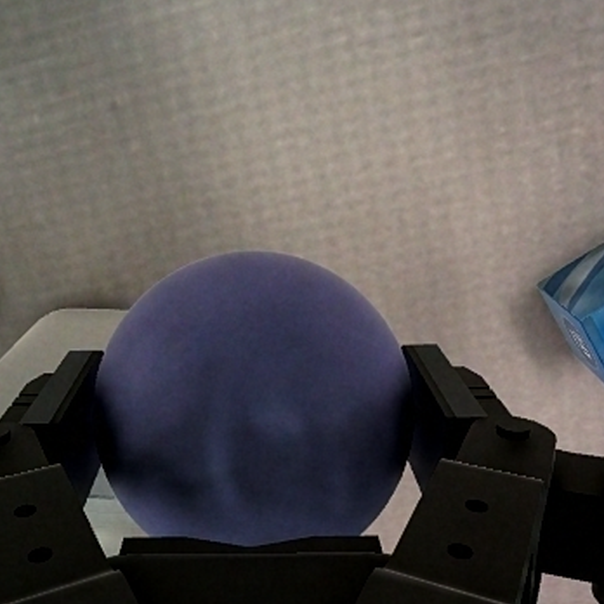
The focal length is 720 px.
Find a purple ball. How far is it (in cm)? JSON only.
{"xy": [268, 433], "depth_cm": 11.4}
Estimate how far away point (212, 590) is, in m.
0.077
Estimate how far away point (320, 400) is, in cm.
11.7
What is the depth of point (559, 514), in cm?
10.2
